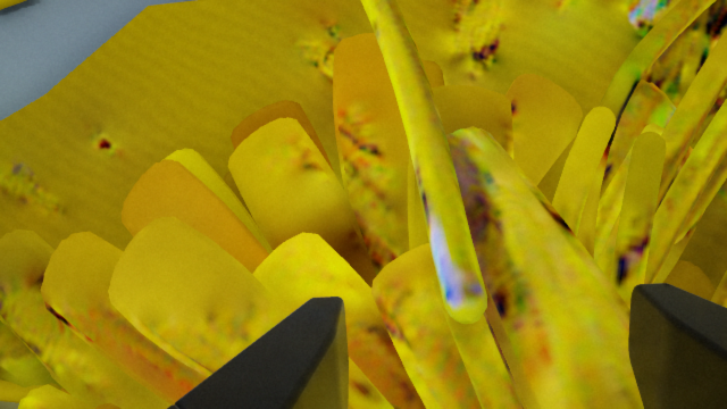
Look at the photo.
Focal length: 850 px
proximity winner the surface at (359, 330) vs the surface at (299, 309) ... the surface at (299, 309)
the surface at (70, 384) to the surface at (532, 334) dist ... 13.1 cm
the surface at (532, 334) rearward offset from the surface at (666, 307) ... 5.9 cm
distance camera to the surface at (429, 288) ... 16.9 cm
